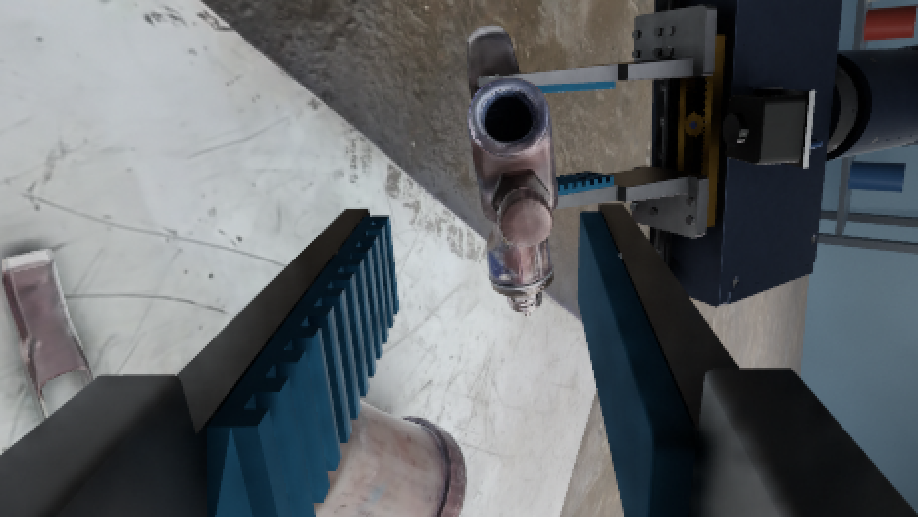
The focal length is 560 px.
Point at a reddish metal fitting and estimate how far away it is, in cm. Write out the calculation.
Location: (521, 217)
Edges: (525, 184), (525, 246)
Span in pixels = 246 − 184 = 62 px
Physical span ≈ 1.3 cm
Distance = focal length × physical span ÷ span in pixels = 560 × 1.3 ÷ 62 = 11.7 cm
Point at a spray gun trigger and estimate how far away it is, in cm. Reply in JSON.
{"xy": [34, 311], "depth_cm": 24.5}
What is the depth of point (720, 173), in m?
0.233
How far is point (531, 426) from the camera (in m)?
0.639
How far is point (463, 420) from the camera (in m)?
0.530
